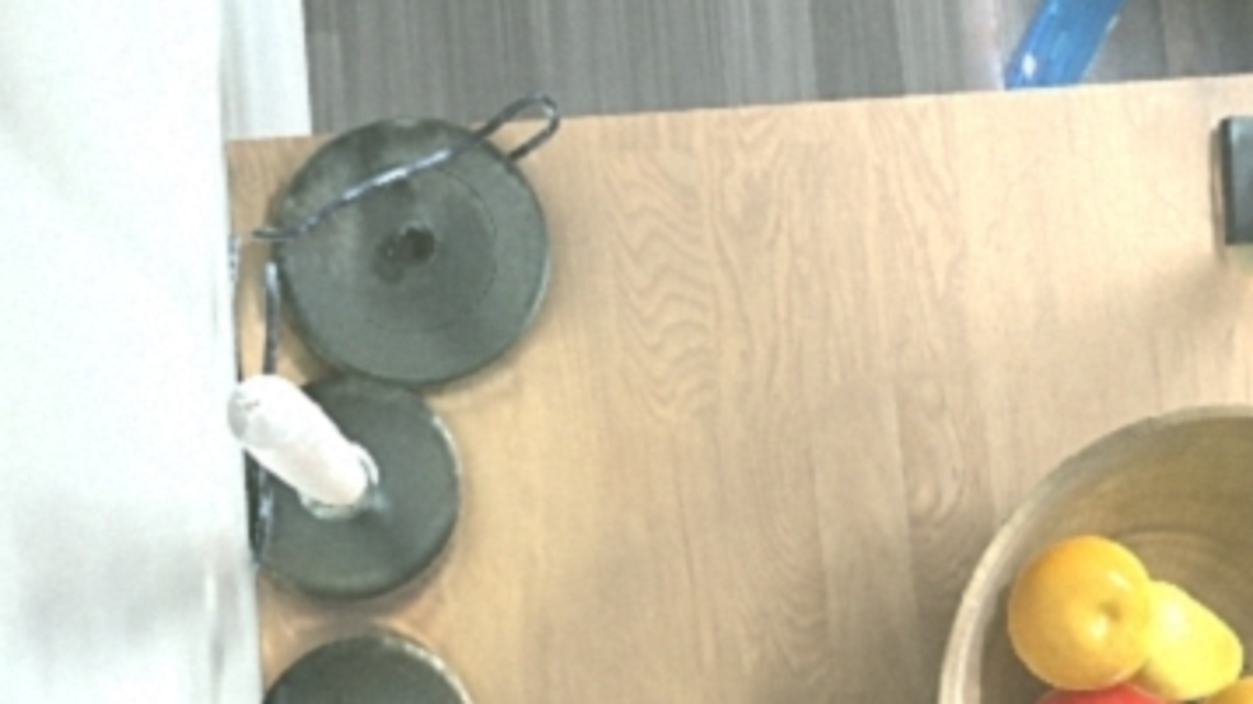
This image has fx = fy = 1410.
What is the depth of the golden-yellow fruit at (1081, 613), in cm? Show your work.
Real span: about 7.6 cm
Edge pixels: (1081, 536), (1081, 689)
Span in pixels = 689 - 536 = 153 px
Depth = focal length * real span / span in pixels = 1410 * 7.6 / 153 = 70.0 cm
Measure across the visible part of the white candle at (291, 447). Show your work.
Real span: about 1.9 cm
Edge pixels: (269, 470), (325, 415)
Span in pixels = sqrt((325 - 269)^2 + (470 - 415)^2) = 78 px
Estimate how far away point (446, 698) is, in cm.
73.5
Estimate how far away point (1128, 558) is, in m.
0.711
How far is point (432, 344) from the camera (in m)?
0.736
